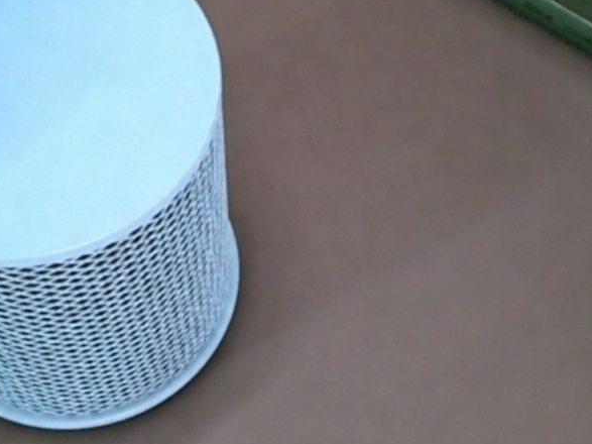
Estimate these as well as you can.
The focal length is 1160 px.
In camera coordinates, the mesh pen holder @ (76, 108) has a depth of 9 inches.
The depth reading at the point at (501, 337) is 13 inches.
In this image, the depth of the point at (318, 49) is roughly 14 inches.
